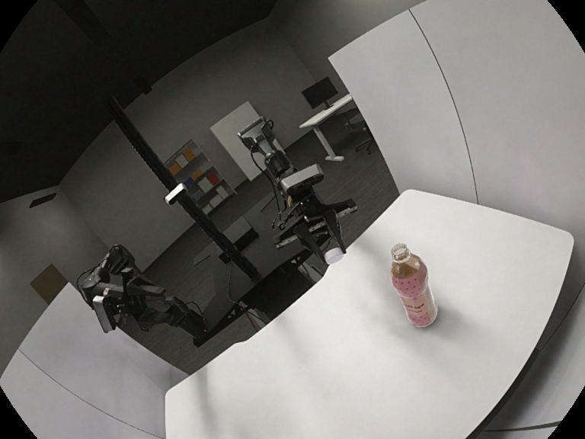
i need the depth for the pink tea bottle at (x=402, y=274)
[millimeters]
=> 318
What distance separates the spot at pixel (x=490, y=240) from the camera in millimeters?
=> 411
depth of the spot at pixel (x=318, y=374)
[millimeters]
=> 441
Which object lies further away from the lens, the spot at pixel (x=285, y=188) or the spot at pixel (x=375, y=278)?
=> spot at pixel (x=375, y=278)
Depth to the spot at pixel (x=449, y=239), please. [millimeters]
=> 500
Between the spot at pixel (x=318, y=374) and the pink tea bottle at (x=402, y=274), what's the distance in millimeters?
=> 313
